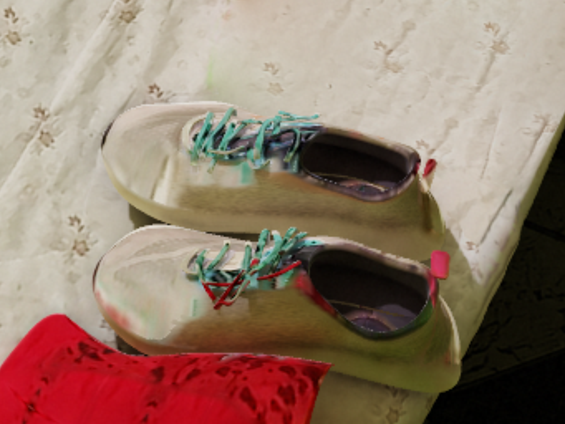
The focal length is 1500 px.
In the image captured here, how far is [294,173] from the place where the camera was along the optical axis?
4.026ft

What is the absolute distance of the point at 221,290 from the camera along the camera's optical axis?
1.211 metres

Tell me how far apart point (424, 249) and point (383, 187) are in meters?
0.063

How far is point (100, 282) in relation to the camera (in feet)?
4.058

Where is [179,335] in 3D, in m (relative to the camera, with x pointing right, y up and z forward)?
(-0.084, -0.101, 1.224)

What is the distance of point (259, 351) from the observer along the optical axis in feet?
4.029

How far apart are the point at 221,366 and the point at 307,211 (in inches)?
6.56

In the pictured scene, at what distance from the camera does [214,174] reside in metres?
1.261

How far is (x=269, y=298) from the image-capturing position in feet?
3.898

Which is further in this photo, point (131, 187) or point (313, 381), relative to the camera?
point (131, 187)

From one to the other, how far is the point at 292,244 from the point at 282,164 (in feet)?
0.244

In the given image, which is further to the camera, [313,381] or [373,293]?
[373,293]

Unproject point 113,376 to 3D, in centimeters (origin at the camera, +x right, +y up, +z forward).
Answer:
(-13.5, -13.1, 119.2)

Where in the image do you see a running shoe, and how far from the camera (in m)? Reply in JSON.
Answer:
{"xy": [191, 292], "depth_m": 1.219}

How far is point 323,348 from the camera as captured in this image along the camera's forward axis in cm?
121.8

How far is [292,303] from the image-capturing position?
118.3 cm

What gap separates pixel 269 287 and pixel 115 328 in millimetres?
139

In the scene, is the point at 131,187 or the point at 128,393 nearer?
the point at 128,393
